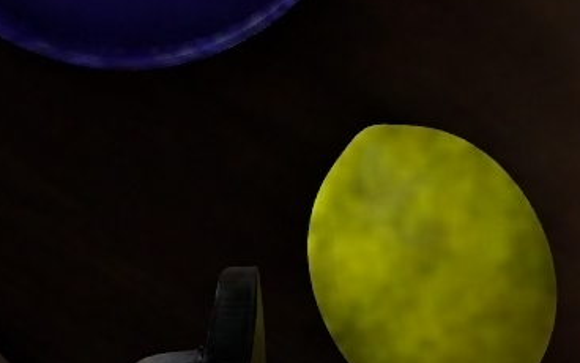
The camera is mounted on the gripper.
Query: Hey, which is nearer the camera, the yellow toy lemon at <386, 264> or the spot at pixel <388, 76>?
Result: yellow toy lemon at <386, 264>
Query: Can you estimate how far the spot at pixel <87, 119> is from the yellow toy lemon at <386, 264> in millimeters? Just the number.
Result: 74
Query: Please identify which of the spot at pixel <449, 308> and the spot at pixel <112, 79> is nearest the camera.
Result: spot at pixel <449, 308>
